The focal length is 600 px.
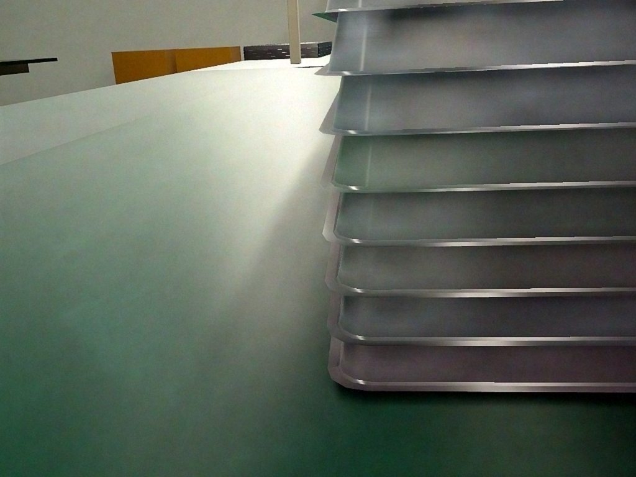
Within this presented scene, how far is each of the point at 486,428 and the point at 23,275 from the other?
0.605 ft

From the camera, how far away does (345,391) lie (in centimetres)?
14.8

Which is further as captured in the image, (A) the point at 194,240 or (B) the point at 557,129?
(A) the point at 194,240

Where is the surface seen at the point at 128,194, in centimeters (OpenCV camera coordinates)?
(-11.1, -2.6, 35.1)

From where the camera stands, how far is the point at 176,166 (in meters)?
0.424

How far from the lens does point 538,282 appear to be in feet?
0.434

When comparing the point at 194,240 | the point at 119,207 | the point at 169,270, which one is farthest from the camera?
the point at 119,207

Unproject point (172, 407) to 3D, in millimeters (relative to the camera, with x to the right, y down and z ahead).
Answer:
(-35, 41, 145)

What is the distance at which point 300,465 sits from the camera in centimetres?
12.3

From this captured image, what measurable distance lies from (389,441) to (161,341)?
0.258ft

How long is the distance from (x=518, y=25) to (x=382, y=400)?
0.088 metres

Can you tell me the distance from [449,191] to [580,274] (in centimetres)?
3.4

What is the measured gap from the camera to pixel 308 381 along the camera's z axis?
0.153 m

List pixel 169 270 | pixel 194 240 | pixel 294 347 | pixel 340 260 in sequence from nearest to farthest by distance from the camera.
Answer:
pixel 340 260
pixel 294 347
pixel 169 270
pixel 194 240

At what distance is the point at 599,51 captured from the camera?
11.6 centimetres

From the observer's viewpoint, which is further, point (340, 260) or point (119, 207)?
point (119, 207)

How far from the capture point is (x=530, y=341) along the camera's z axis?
13.5cm

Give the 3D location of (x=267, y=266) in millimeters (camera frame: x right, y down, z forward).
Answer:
(-19, 11, 231)

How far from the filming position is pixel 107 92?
1067 mm

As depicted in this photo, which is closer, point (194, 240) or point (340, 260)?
point (340, 260)

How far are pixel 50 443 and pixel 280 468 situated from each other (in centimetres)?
5.3

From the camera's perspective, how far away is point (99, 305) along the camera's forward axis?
204 millimetres

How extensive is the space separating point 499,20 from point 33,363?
14.8cm
